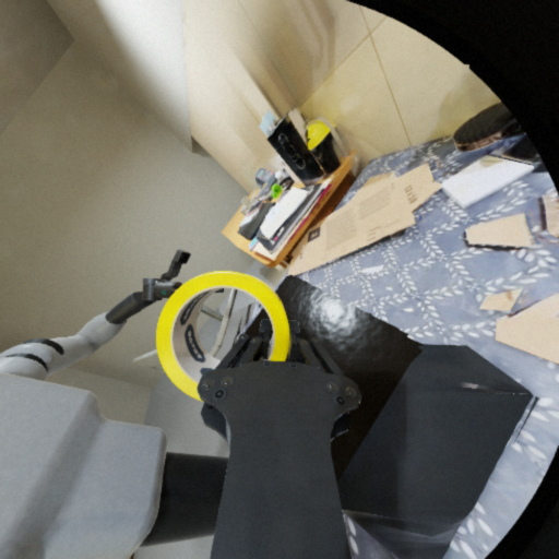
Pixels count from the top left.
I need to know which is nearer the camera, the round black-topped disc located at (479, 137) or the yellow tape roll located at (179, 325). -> The yellow tape roll
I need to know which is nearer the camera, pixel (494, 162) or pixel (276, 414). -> Pixel (276, 414)
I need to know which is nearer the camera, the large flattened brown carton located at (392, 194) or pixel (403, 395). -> Pixel (403, 395)
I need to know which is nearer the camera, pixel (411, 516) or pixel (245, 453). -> Pixel (245, 453)
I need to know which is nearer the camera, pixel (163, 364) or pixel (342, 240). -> Pixel (163, 364)
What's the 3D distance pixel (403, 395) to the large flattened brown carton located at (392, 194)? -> About 482 mm
